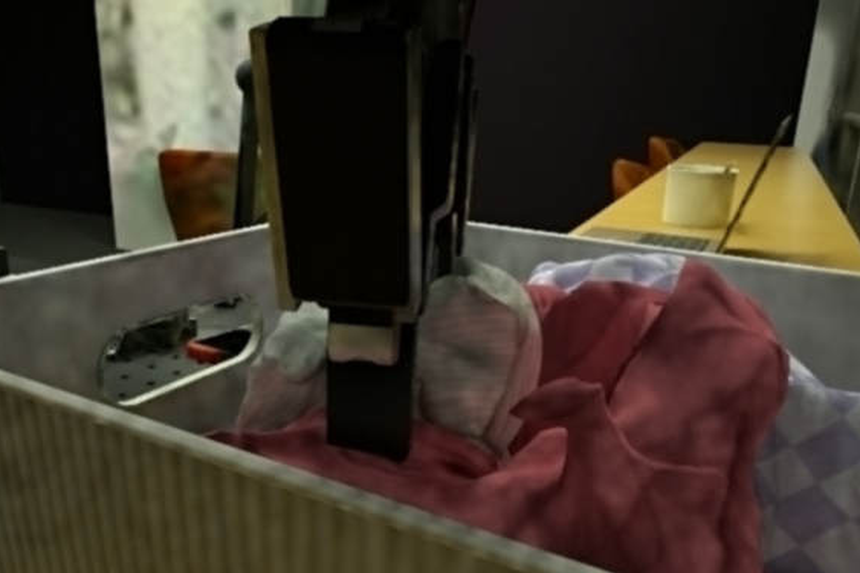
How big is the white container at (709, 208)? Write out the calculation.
True size ≈ 11.4 cm
Edges: (666, 193), (731, 200)
Apparent size = √((731 − 666)² + (200 − 193)²) = 65 px
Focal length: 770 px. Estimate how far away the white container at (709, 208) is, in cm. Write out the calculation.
Depth = focal length × true size ÷ apparent size = 770 × 11.4 ÷ 65 = 135.0 cm
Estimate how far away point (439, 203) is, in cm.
18.4
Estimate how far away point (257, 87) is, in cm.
14.7
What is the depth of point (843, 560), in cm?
25.3
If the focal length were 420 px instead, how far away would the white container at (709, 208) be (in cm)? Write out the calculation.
Depth = focal length × true size ÷ apparent size = 420 × 11.4 ÷ 65 = 73.7 cm
